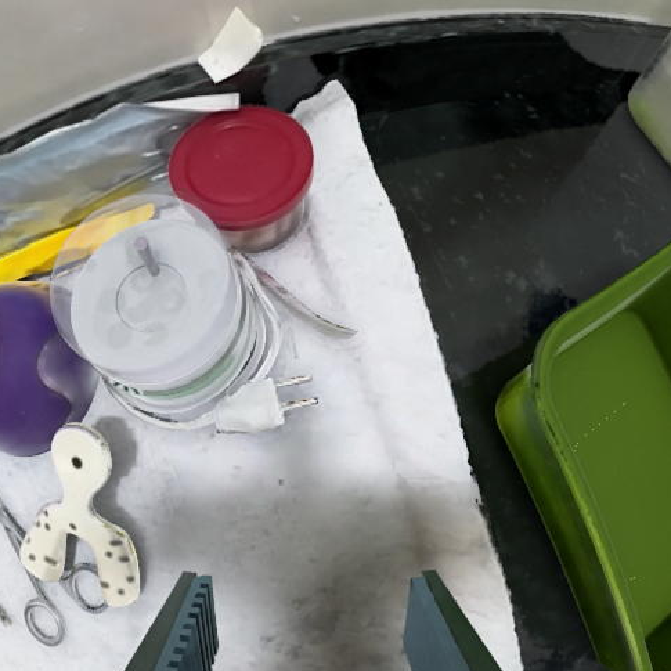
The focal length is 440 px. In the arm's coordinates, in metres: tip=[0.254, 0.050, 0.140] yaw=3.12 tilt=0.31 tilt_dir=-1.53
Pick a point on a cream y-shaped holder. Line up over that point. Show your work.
Cream y-shaped holder: at (46, 533)
Spot straight below the gripper: (310, 536)
Error right in the picture ~ -0.139 m
Error up in the picture ~ -0.009 m
Picture right, in the arm's axes = (cos(yaw), sin(yaw)) = (cos(3.12), sin(3.12)) = (-1.000, 0.022)
Picture up, in the arm's axes = (-sin(yaw), cos(yaw)) = (-0.022, -1.000)
Move = error right * picture right + error up * picture up = -0.139 * (-1.000, 0.022) + (-0.009) * (-0.022, -1.000) = (0.139, 0.006) m
Goal = tip + move = (0.254, 0.050) + (0.139, 0.006) = (0.393, 0.056) m
Distance to move = sqrt(0.139**2 + 0.006**2) = 0.139 m
Lined up already (within 0.02 m)? 0.139 >= 0.02, so no
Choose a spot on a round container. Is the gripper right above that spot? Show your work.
Round container: at (263, 410)
Spot straight below the gripper: (310, 536)
Error right in the picture ~ -0.022 m
Error up in the picture ~ 0.066 m
Picture right, in the arm's axes = (cos(yaw), sin(yaw)) = (cos(3.12), sin(3.12)) = (-1.000, 0.022)
Picture up, in the arm's axes = (-sin(yaw), cos(yaw)) = (-0.022, -1.000)
Move = error right * picture right + error up * picture up = -0.022 * (-1.000, 0.022) + 0.066 * (-0.022, -1.000) = (0.021, -0.066) m
Goal = tip + move = (0.254, 0.050) + (0.021, -0.066) = (0.275, -0.016) m
Distance to move = sqrt(0.021**2 + (-0.066)**2) = 0.069 m
Lined up (within 0.02 m)? 0.069 >= 0.02, so no
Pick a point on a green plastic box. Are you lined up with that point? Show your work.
Green plastic box: at (628, 399)
Spot straight below the gripper: (310, 536)
Error right in the picture ~ 0.184 m
Error up in the picture ~ 0.060 m
Picture right, in the arm's axes = (cos(yaw), sin(yaw)) = (cos(3.12), sin(3.12)) = (-1.000, 0.022)
Picture up, in the arm's axes = (-sin(yaw), cos(yaw)) = (-0.022, -1.000)
Move = error right * picture right + error up * picture up = 0.184 * (-1.000, 0.022) + 0.060 * (-0.022, -1.000) = (-0.185, -0.056) m
Goal = tip + move = (0.254, 0.050) + (-0.185, -0.056) = (0.069, -0.006) m
Distance to move = sqrt((-0.185)**2 + (-0.056)**2) = 0.193 m
Lined up (within 0.02 m)? 0.193 >= 0.02, so no
